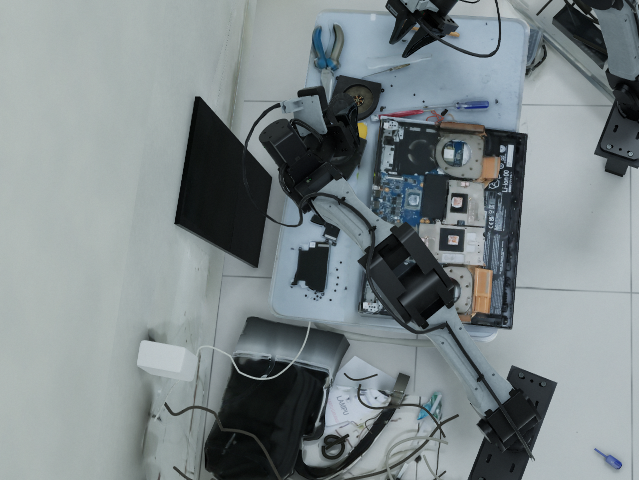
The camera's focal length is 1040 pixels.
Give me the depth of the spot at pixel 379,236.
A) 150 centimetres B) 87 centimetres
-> A
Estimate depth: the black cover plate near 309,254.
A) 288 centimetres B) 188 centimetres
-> B
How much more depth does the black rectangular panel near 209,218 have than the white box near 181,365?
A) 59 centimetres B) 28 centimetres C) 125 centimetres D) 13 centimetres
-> B
